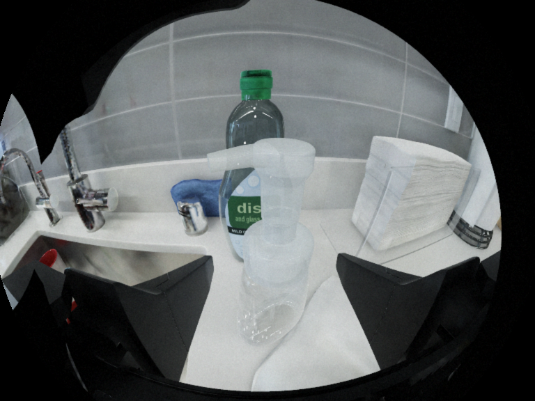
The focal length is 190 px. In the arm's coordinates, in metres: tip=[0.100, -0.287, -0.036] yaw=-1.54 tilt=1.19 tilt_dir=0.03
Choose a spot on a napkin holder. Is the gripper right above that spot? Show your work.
Napkin holder: pixel (355, 218)
Spot straight below the gripper: (274, 287)
Gap right in the picture ≈ 0.105 m
Gap up in the picture ≈ 0.098 m
Picture right, in the arm's axes = (cos(yaw), sin(yaw)) = (cos(-1.54), sin(-1.54)) = (0.031, -1.000)
Picture up, in the arm's axes = (-sin(yaw), cos(yaw)) = (1.000, 0.031)
Move = gap right × picture right + gap up × picture up = 0.105 × (0.031, -1.000) + 0.098 × (1.000, 0.031) = (0.101, -0.102) m
New position = tip + move = (0.100, -0.287) + (0.101, -0.102) = (0.201, -0.389) m
Distance to move = √(0.101² + (-0.102)²) = 0.144 m
Lined up (within 0.02 m)? 0.144 ≥ 0.02, so no
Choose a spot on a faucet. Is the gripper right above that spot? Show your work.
Faucet: pixel (67, 148)
Spot straight below the gripper: (274, 287)
Gap right in the picture ≈ -0.359 m
Gap up in the picture ≈ 0.150 m
Picture right, in the arm's axes = (cos(yaw), sin(yaw)) = (cos(-1.54), sin(-1.54)) = (0.031, -1.000)
Picture up, in the arm's axes = (-sin(yaw), cos(yaw)) = (1.000, 0.031)
Move = gap right × picture right + gap up × picture up = -0.359 × (0.031, -1.000) + 0.150 × (1.000, 0.031) = (0.139, 0.364) m
New position = tip + move = (0.100, -0.287) + (0.139, 0.364) = (0.239, 0.077) m
Distance to move = √(0.139² + 0.364²) = 0.390 m
Lined up (within 0.02 m)? 0.390 ≥ 0.02, so no
